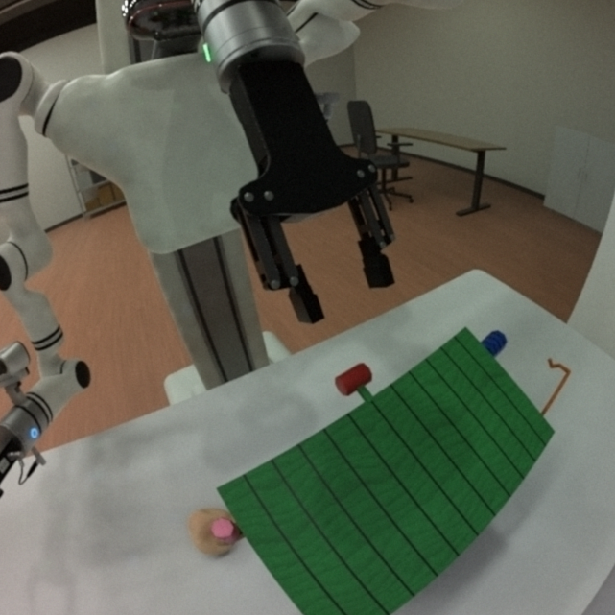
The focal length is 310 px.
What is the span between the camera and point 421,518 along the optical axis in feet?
0.47

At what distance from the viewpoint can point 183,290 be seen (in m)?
0.62

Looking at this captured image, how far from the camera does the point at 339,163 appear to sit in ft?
0.53

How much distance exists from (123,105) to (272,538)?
422 millimetres

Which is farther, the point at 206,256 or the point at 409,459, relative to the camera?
the point at 206,256

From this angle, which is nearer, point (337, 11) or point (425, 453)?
point (425, 453)

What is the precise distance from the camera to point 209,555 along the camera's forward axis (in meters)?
0.27

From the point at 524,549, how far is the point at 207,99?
0.67m

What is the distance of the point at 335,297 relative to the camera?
6.211 ft

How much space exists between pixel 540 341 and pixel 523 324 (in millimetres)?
53

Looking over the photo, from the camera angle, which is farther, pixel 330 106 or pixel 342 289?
pixel 342 289

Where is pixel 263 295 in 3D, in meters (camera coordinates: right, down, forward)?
(-0.280, -0.073, 1.970)

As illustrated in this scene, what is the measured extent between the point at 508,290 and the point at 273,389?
0.56m

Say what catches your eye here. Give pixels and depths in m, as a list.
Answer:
- wooden structure (345, 519): 0.144 m

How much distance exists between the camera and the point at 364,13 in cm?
27.5

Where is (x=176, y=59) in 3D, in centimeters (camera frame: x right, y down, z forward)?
(-16.0, -29.8, 27.0)

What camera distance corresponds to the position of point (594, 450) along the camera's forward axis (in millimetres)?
294

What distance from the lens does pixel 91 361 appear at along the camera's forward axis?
158.2cm
